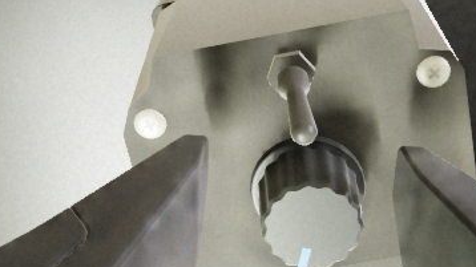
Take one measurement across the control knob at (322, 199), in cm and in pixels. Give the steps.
Real span ~ 2.1 cm
Edge pixels: (256, 212), (365, 192)
Span in the image = sqrt((365 - 256)**2 + (212 - 192)**2) = 111 px
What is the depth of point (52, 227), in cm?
7.0
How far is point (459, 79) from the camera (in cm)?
11.5
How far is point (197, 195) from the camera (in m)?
0.095
